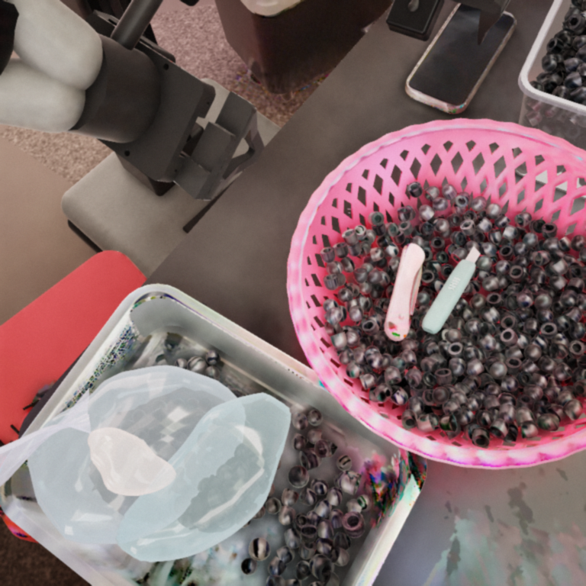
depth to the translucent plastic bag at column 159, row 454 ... 50 cm
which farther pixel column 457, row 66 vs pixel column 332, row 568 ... Pixel column 457, row 66
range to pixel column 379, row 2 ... 151 cm
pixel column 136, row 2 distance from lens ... 35 cm
